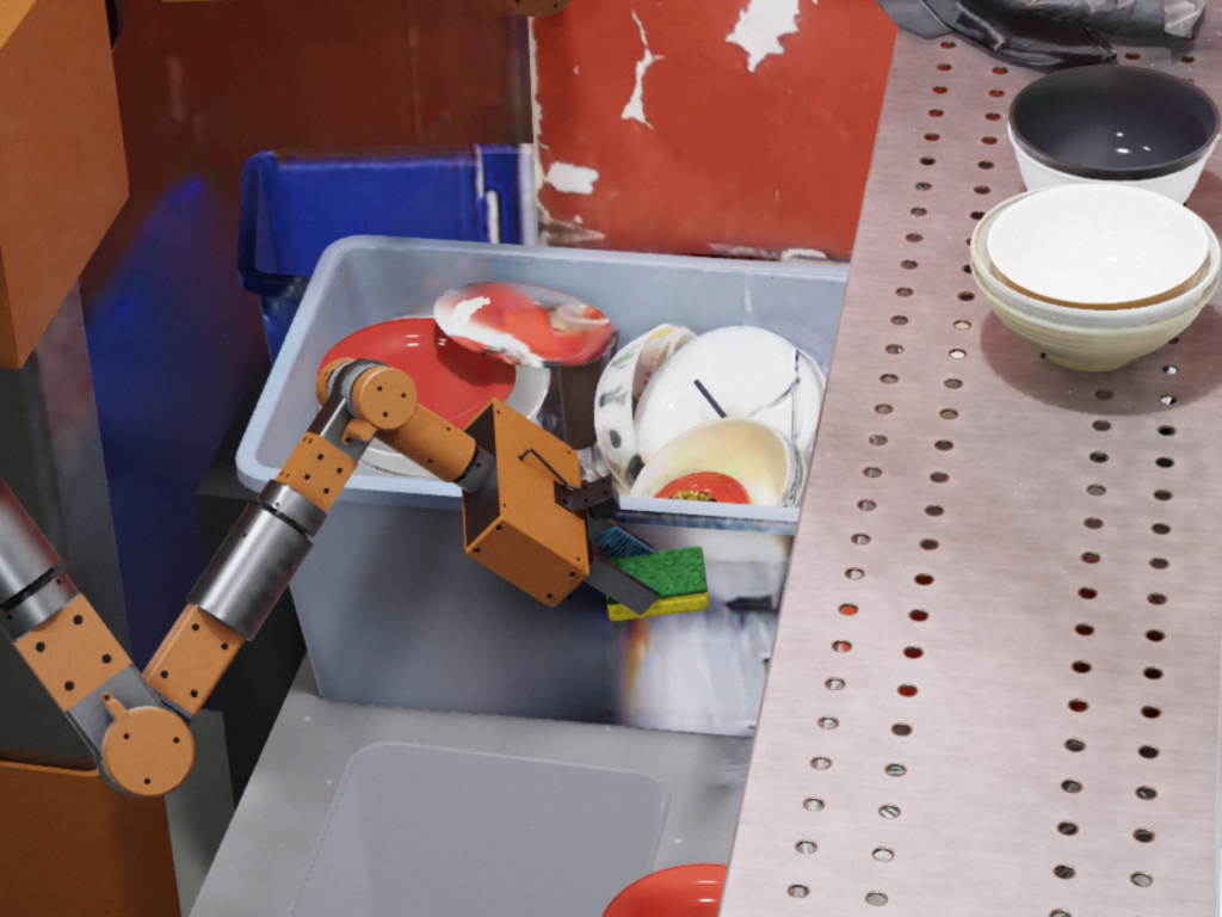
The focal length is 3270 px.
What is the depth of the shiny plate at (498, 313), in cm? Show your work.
True size: about 17.7 cm
Edges: (434, 306), (614, 342)
Apparent size = sqrt((614 - 434)^2 + (342 - 306)^2) = 184 px
Depth = focal length * true size / apparent size = 3270 * 17.7 / 184 = 314.6 cm
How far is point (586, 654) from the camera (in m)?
3.04
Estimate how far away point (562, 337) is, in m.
3.19
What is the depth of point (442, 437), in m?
2.48
